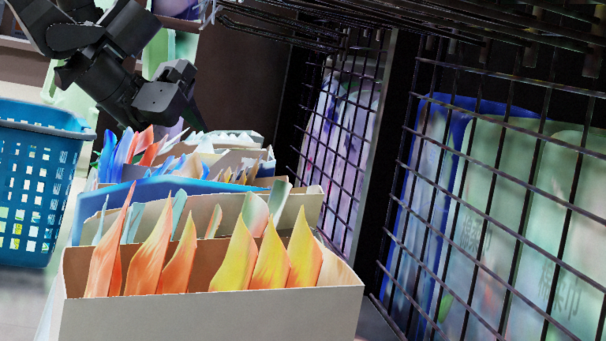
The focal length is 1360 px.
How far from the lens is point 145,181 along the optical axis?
113.4cm

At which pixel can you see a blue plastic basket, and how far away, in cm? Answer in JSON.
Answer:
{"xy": [76, 130], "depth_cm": 209.4}

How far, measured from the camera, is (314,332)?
0.74 m

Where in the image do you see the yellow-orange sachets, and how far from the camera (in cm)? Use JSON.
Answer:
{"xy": [307, 253], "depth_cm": 80.4}

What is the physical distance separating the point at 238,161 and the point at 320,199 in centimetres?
34.3

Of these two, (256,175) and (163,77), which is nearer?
(256,175)

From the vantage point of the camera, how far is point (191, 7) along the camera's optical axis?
238.8 cm

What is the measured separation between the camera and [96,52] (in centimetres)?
171.7

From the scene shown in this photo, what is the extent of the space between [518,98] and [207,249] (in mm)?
769

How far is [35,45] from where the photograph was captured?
5.550 ft

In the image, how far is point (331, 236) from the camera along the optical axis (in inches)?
71.01

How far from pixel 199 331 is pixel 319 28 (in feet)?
3.85

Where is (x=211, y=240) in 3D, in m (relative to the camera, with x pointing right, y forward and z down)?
(-0.060, 0.889, 0.046)

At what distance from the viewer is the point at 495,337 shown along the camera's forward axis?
1.00 metres

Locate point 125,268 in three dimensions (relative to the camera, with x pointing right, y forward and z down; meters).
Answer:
(-0.116, 0.886, 0.064)

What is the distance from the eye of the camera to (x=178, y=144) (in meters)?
1.50

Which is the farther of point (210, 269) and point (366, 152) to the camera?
point (366, 152)

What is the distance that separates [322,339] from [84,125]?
1.34 metres

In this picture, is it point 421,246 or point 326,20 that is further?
point 326,20

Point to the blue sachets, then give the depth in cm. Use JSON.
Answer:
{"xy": [113, 171], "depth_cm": 130.1}
